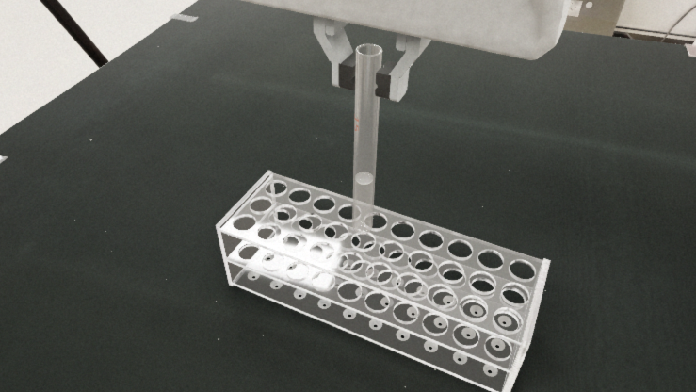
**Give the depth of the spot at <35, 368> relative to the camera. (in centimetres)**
40.3 cm

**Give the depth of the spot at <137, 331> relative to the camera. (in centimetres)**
42.9 cm

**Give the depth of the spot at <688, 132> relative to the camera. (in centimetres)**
65.2 cm

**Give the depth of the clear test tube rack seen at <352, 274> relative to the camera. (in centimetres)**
38.1 cm

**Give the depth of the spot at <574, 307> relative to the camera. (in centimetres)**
44.8 cm

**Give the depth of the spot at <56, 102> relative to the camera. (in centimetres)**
69.9 cm

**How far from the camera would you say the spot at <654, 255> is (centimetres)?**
49.4 cm

